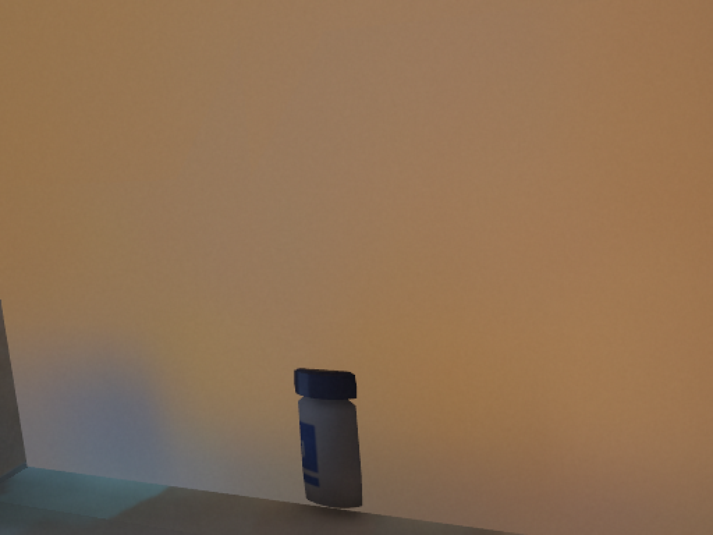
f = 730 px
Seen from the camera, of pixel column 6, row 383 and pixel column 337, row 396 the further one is pixel column 6, row 383.
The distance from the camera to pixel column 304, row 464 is 382 millimeters.
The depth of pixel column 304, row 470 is 383 millimeters.
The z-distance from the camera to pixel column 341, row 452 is 369 millimeters.
